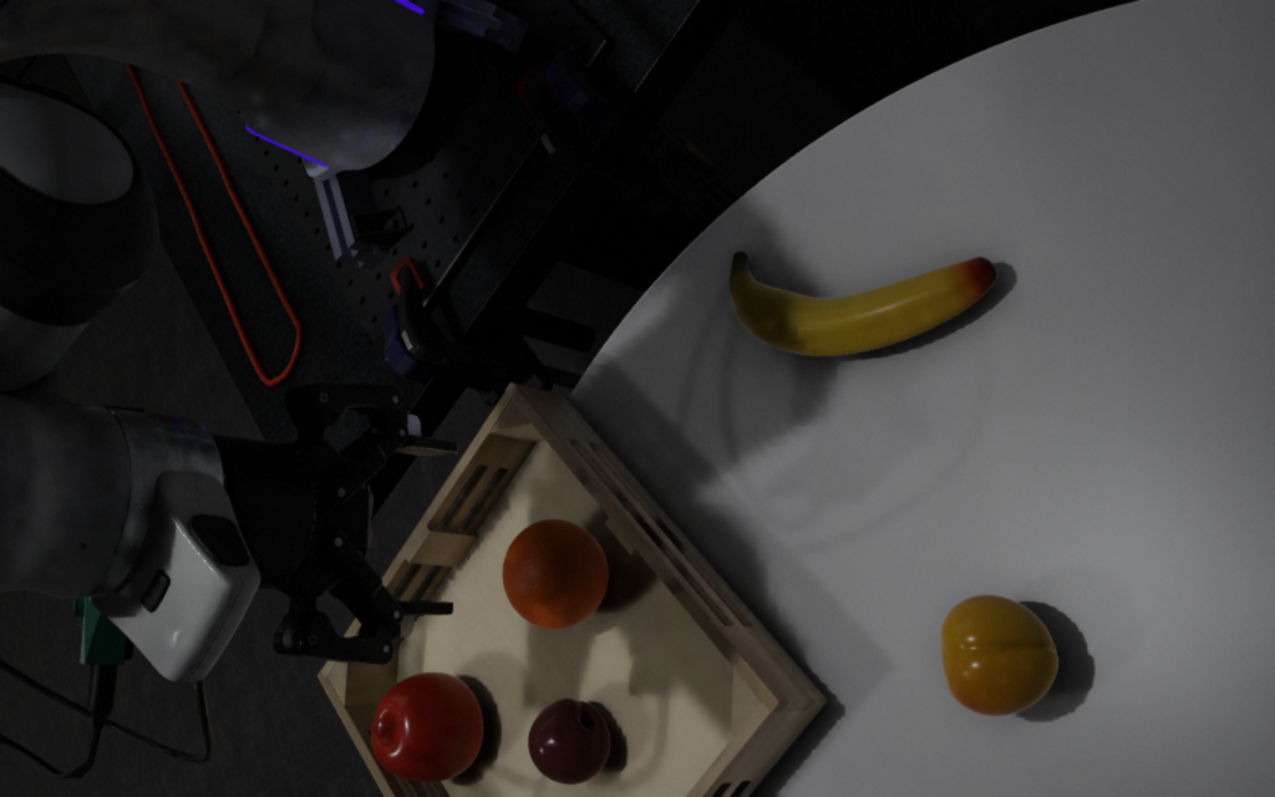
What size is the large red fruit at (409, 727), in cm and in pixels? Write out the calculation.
Real size ≈ 7.7 cm
Edge pixels: (371, 727), (482, 727)
Size in pixels = 482 − 371 = 111 px
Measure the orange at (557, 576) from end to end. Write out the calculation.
Real size ≈ 7.0 cm
Edge pixels: (516, 536), (593, 612)
Size in pixels = √((593 − 516)² + (612 − 536)²) = 108 px
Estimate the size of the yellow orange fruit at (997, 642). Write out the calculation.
Real size ≈ 5.9 cm
Edge pixels: (992, 595), (1007, 714)
Size in pixels = √((1007 − 992)² + (714 − 595)²) = 120 px
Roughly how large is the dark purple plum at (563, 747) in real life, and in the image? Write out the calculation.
Real size ≈ 5.3 cm
Edge pixels: (540, 771), (599, 712)
Size in pixels = √((599 − 540)² + (771 − 712)²) = 83 px
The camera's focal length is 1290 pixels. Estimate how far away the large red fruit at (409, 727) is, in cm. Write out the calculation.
Depth = focal length × real size / size in pixels = 1290 × 7.7 / 111 = 89.5 cm
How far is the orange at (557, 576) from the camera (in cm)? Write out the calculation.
Depth = focal length × real size / size in pixels = 1290 × 7.0 / 108 = 83.6 cm
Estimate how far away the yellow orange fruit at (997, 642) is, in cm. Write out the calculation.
Depth = focal length × real size / size in pixels = 1290 × 5.9 / 120 = 63.4 cm
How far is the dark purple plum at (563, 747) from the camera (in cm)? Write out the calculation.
Depth = focal length × real size / size in pixels = 1290 × 5.3 / 83 = 82.4 cm
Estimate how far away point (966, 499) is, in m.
0.72
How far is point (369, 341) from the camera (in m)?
1.07
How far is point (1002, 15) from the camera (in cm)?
158.8
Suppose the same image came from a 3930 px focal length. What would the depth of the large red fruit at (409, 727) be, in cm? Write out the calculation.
Depth = focal length × real size / size in pixels = 3930 × 7.7 / 111 = 272.6 cm
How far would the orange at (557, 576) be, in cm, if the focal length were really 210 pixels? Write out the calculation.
Depth = focal length × real size / size in pixels = 210 × 7.0 / 108 = 13.6 cm
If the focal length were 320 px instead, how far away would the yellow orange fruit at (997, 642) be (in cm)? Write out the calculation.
Depth = focal length × real size / size in pixels = 320 × 5.9 / 120 = 15.7 cm
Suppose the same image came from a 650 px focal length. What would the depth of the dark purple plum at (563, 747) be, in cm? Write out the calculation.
Depth = focal length × real size / size in pixels = 650 × 5.3 / 83 = 41.5 cm
